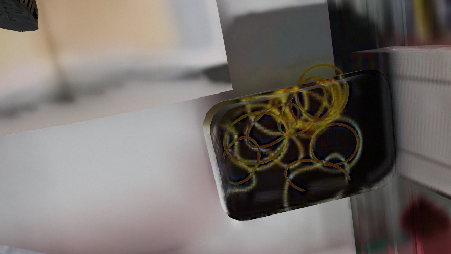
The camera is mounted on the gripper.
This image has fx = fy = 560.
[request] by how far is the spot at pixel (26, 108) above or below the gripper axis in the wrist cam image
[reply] The spot at pixel (26, 108) is 29 mm up.
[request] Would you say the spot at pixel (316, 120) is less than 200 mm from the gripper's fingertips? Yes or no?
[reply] yes
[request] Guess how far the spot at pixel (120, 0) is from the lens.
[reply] About 239 mm from the camera.
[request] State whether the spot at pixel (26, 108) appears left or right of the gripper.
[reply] Easy: left.
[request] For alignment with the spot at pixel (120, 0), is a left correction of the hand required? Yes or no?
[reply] no
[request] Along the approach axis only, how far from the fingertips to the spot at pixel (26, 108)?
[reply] The spot at pixel (26, 108): 34 mm.
